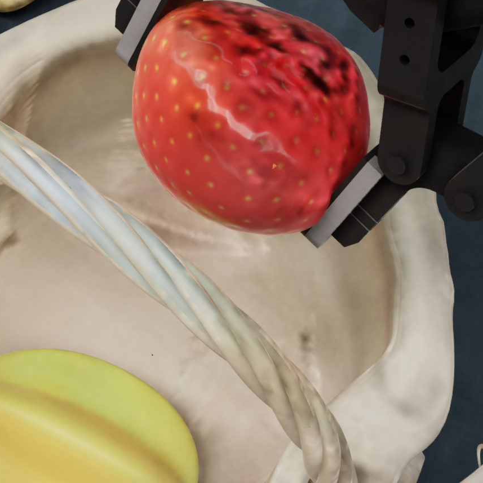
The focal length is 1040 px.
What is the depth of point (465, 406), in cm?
46.4
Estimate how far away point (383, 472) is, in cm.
32.3
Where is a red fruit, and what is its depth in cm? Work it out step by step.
Location: (235, 113)
Opposite edges: (132, 97), (369, 140)
Size in pixels = sqrt((369 - 132)^2 + (140 - 97)^2) = 241 px
Actual size ≈ 6.3 cm
Depth = focal length * actual size / size in pixels = 1040 * 6.3 / 241 = 27.2 cm
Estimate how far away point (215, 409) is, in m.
0.426
